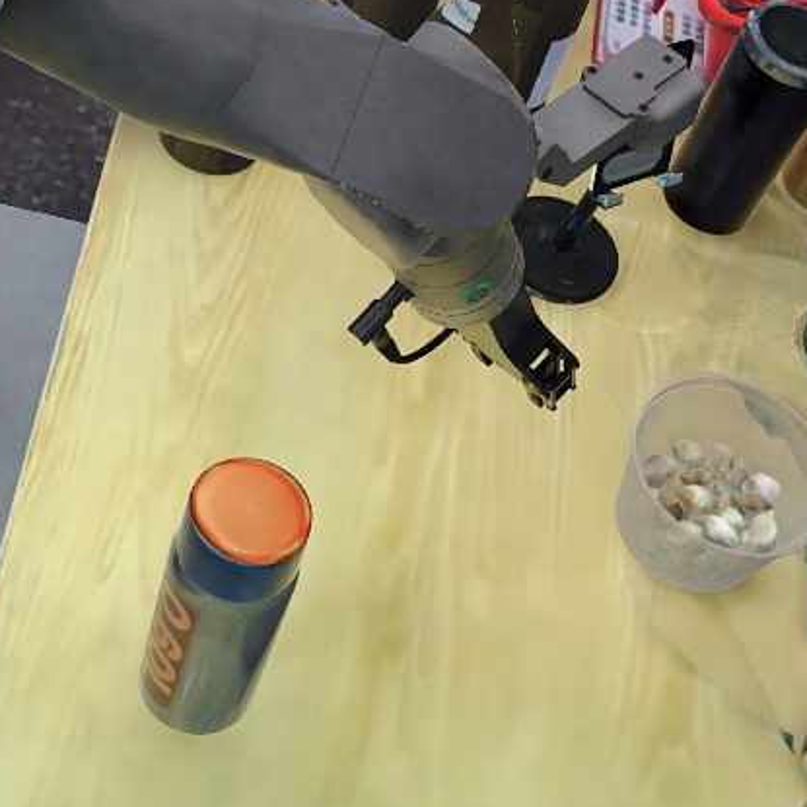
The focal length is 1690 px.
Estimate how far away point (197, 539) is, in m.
0.811
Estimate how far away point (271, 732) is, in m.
0.986
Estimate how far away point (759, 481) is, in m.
1.118
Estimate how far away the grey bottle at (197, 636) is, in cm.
89.3
